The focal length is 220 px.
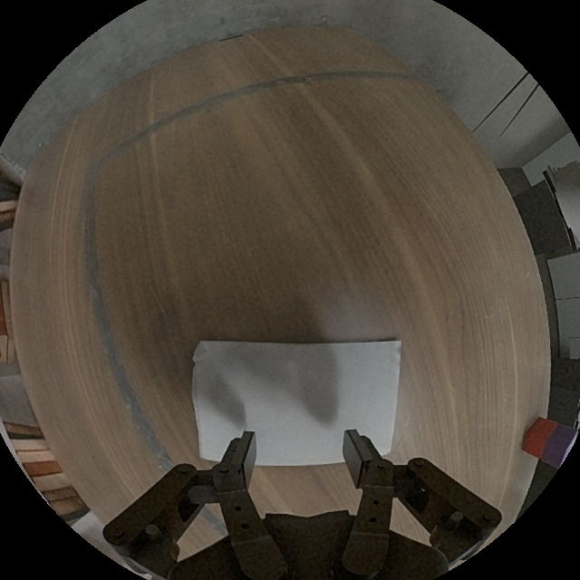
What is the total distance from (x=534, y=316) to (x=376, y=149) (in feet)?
0.900

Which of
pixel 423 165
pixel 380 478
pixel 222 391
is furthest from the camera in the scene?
pixel 423 165

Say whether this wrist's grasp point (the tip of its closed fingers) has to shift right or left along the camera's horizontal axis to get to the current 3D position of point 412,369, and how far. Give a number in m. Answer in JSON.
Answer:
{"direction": "right", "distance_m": 0.089}

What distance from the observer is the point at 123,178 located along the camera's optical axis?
0.161m

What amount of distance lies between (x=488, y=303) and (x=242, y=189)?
0.806 ft

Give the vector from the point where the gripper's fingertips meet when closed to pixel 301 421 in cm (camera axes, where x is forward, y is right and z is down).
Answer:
(2.5, 0.2, -0.3)

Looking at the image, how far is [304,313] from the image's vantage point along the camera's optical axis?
15.1cm

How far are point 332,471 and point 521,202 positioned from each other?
1.947 ft

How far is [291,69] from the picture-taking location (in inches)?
7.08

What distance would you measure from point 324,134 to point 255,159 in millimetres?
69

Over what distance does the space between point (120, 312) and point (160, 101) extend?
25.6 cm

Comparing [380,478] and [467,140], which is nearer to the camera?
[380,478]

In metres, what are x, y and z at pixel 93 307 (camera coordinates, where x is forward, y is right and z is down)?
(0.148, -0.180, 0.016)

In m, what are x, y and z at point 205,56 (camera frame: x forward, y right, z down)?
(0.186, -0.130, -0.357)

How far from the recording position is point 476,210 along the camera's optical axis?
6.42 inches

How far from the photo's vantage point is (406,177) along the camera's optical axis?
16.4cm

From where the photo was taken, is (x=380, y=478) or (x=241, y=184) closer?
(x=380, y=478)

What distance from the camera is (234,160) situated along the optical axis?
6.41 inches

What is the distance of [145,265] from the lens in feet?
0.501

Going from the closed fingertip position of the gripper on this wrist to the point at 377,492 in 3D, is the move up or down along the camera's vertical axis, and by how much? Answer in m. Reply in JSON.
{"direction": "up", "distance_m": 0.022}

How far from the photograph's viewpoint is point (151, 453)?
13.6 centimetres

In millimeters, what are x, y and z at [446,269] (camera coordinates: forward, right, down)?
(156, 132, -17)

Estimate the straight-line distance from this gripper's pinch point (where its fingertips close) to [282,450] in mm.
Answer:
34

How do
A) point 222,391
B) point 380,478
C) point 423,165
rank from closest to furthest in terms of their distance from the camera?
1. point 380,478
2. point 222,391
3. point 423,165

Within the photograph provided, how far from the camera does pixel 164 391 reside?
14.3 cm

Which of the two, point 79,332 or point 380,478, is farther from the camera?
point 79,332

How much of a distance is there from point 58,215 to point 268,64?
32.9cm
